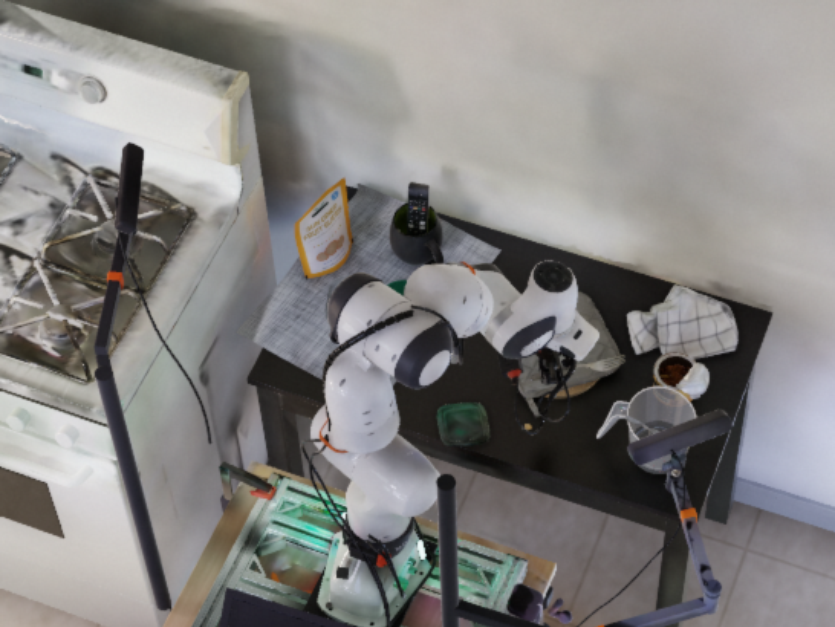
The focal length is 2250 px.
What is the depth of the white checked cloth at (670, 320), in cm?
437.6
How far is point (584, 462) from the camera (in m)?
4.197
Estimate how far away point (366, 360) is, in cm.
351.1
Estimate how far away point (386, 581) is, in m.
3.939
